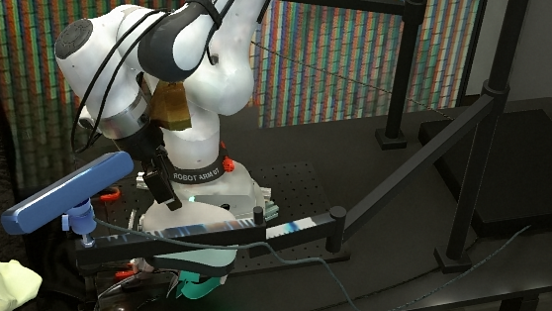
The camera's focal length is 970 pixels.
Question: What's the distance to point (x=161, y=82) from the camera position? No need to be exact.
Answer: 1.6 m

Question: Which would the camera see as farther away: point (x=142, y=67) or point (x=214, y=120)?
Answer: point (x=214, y=120)

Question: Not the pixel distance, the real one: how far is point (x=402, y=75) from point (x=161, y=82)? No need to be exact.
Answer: 0.7 m

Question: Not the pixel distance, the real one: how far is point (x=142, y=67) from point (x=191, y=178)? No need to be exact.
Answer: 0.4 m

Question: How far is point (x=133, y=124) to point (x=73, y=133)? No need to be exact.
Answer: 0.1 m

